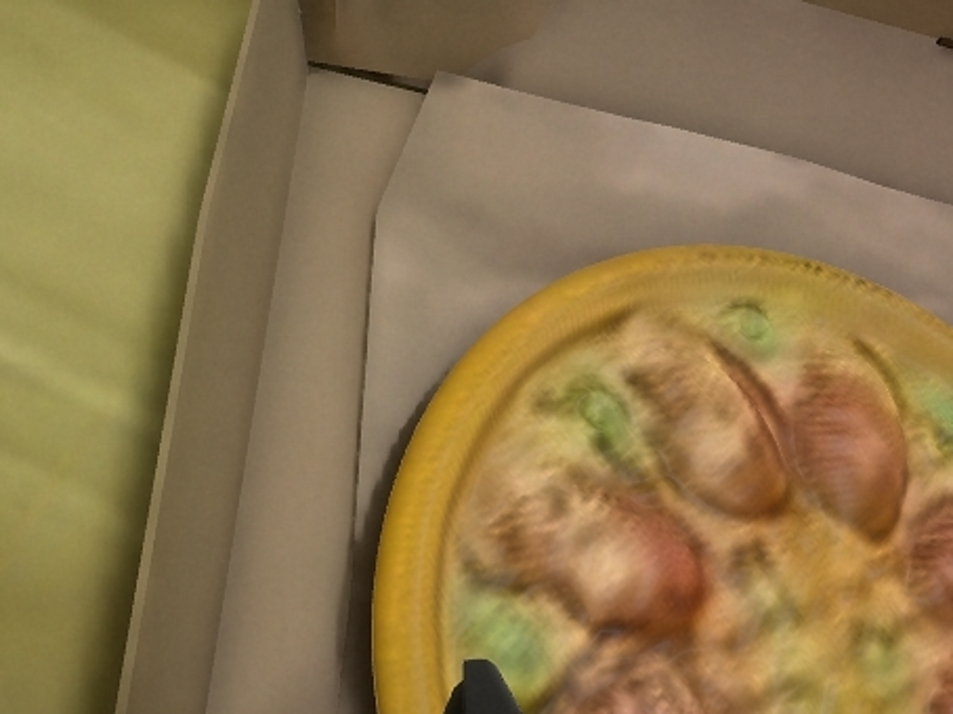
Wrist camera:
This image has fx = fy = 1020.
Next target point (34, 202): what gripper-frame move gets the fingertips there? Left by 3.3in, up by 1.0in, forward by 4.6in.
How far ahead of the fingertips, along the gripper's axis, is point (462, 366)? 3.4in.
